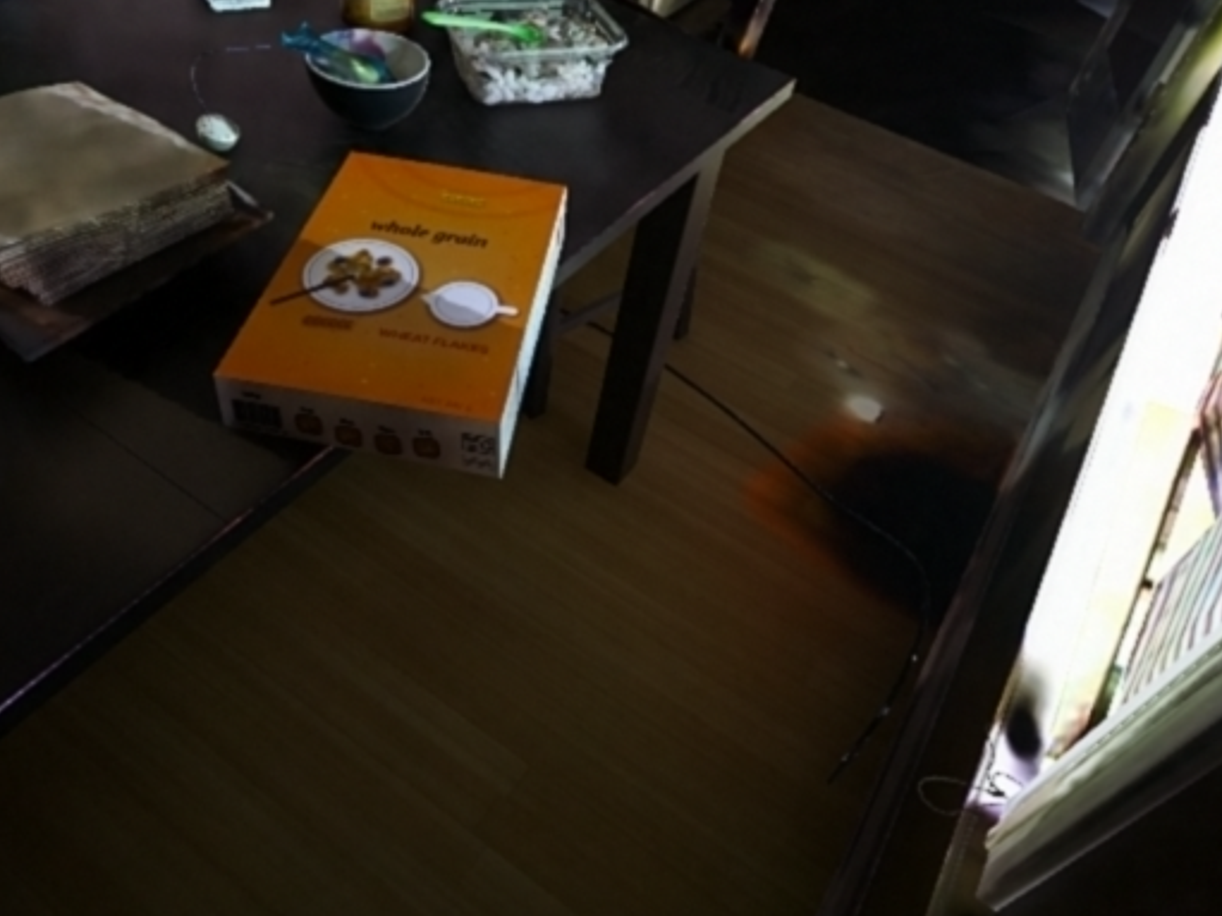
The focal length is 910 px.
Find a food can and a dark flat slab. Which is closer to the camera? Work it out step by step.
Food can: pixel (357, 1), depth: about 101.2 cm
Dark flat slab: pixel (44, 326), depth: about 60.8 cm
Compare the depths: 60.8 < 101.2
Closer to the camera: dark flat slab
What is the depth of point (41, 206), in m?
0.62
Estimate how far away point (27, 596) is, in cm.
51.7
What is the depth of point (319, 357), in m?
0.61
